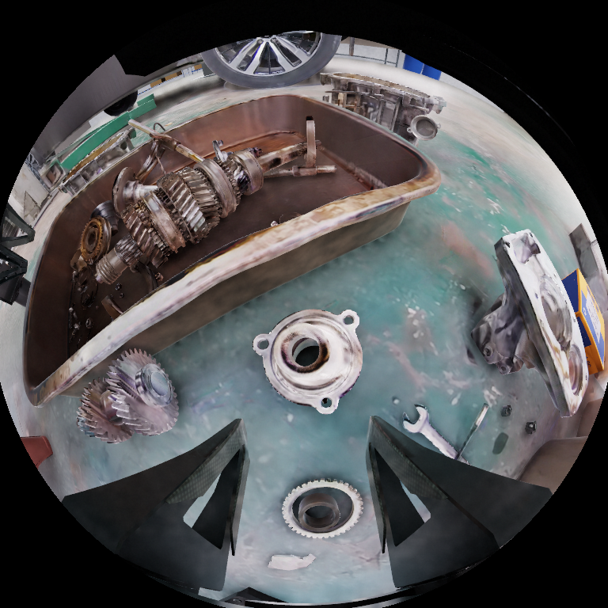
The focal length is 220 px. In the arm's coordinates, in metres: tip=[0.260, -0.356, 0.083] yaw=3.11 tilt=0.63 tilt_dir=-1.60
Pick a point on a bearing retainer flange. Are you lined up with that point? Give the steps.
Bearing retainer flange: pixel (307, 387)
Where the gripper would land if lowered straight down: (306, 409)
Error right in the image ≈ 0.001 m
Error up in the image ≈ 0.021 m
Image right, in the arm's axes = (cos(yaw), sin(yaw)) = (cos(3.11), sin(3.11)) = (-1.000, 0.032)
Image up, in the arm's axes = (-sin(yaw), cos(yaw)) = (-0.032, -1.000)
Move = error right · image right + error up · image up = 0.001 · (-1.000, 0.032) + 0.021 · (-0.032, -1.000) = (-0.002, -0.021) m
New position = tip + move = (0.260, -0.356) + (-0.002, -0.021) = (0.258, -0.377) m
Distance to move = √((-0.002)² + (-0.021)²) = 0.021 m
Lined up (within 0.02 m)? 0.021 ≥ 0.02, so no
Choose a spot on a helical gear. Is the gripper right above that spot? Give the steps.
Helical gear: pixel (106, 413)
Where the gripper would land if lowered straight down: (306, 409)
Error right in the image ≈ -0.200 m
Error up in the image ≈ -0.026 m
Image right, in the arm's axes = (cos(yaw), sin(yaw)) = (cos(3.11), sin(3.11)) = (-1.000, 0.032)
Image up, in the arm's axes = (-sin(yaw), cos(yaw)) = (-0.032, -1.000)
Move = error right · image right + error up · image up = -0.200 · (-1.000, 0.032) + (-0.026) · (-0.032, -1.000) = (0.201, 0.020) m
New position = tip + move = (0.260, -0.356) + (0.201, 0.020) = (0.461, -0.336) m
Distance to move = √(0.201² + 0.020²) = 0.202 m
Lined up (within 0.02 m)? 0.202 ≥ 0.02, so no
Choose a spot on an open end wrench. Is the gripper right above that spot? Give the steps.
Open end wrench: pixel (426, 431)
Where the gripper would land if lowered straight down: (306, 409)
Error right in the image ≈ 0.125 m
Error up in the image ≈ -0.039 m
Image right, in the arm's axes = (cos(yaw), sin(yaw)) = (cos(3.11), sin(3.11)) = (-1.000, 0.032)
Image up, in the arm's axes = (-sin(yaw), cos(yaw)) = (-0.032, -1.000)
Move = error right · image right + error up · image up = 0.125 · (-1.000, 0.032) + (-0.039) · (-0.032, -1.000) = (-0.124, 0.043) m
New position = tip + move = (0.260, -0.356) + (-0.124, 0.043) = (0.136, -0.313) m
Distance to move = √((-0.124)² + 0.043²) = 0.131 m
Lined up (within 0.02 m)? 0.131 ≥ 0.02, so no
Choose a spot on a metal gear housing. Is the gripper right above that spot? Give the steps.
Metal gear housing: pixel (541, 314)
Where the gripper would land if lowered straight down: (306, 409)
Error right in the image ≈ 0.208 m
Error up in the image ≈ 0.048 m
Image right, in the arm's axes = (cos(yaw), sin(yaw)) = (cos(3.11), sin(3.11)) = (-1.000, 0.032)
Image up, in the arm's axes = (-sin(yaw), cos(yaw)) = (-0.032, -1.000)
Move = error right · image right + error up · image up = 0.208 · (-1.000, 0.032) + 0.048 · (-0.032, -1.000) = (-0.210, -0.041) m
New position = tip + move = (0.260, -0.356) + (-0.210, -0.041) = (0.050, -0.397) m
Distance to move = √((-0.210)² + (-0.041)²) = 0.214 m
Lined up (within 0.02 m)? 0.214 ≥ 0.02, so no
